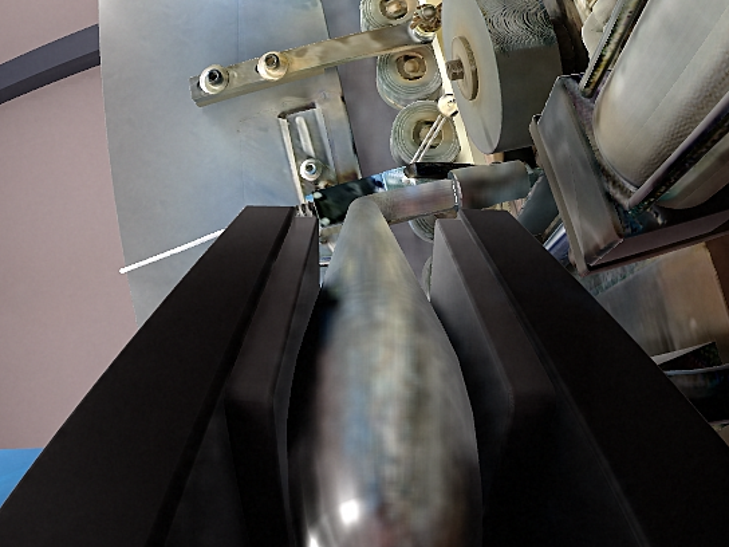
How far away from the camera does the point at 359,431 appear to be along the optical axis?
0.03 meters

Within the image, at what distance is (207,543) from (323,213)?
378mm

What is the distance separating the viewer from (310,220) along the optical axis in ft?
0.20

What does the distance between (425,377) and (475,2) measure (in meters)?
0.29

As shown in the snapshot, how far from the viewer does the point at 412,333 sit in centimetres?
3.7

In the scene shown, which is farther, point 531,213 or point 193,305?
point 531,213

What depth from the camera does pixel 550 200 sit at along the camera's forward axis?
257 mm

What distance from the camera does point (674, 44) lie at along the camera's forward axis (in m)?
0.08

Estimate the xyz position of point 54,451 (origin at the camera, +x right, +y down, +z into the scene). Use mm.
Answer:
(-16, 10, 22)

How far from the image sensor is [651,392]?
0.03m

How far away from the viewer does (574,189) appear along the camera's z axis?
0.14 meters

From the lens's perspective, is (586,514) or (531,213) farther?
(531,213)

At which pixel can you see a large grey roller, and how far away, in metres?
(496, 63), 0.263 metres

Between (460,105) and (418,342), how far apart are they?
0.37 metres

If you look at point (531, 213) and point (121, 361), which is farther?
point (531, 213)

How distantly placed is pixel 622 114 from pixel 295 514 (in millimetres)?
118

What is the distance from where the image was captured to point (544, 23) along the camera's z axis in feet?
0.85

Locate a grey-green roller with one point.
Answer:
[398, 79]

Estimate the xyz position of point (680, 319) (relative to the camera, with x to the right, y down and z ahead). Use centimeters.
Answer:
(12.6, 2.1, 17.8)
